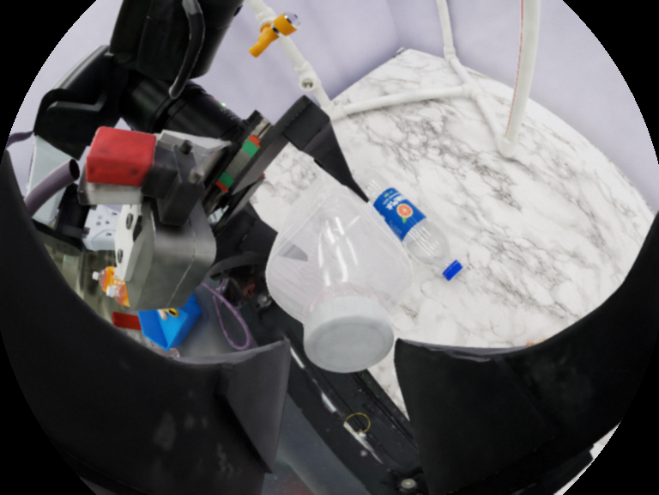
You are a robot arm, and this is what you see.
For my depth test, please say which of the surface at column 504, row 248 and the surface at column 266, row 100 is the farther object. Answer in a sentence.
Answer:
Checking the surface at column 504, row 248 against the surface at column 266, row 100, the farther from the camera turns out to be the surface at column 266, row 100.
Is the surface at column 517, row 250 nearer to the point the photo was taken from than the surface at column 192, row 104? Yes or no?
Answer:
no
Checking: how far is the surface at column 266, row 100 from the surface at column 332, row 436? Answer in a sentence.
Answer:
Measured in 3D, the distance from the surface at column 266, row 100 to the surface at column 332, row 436 is 75.7cm.
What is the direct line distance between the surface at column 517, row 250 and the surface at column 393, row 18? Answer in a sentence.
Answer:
As the crow flies, the surface at column 517, row 250 to the surface at column 393, row 18 is 75.6cm.
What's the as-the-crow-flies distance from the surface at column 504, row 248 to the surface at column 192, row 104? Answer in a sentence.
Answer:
The vector from the surface at column 504, row 248 to the surface at column 192, row 104 has a length of 42.9cm.
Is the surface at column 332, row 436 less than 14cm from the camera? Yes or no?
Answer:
no
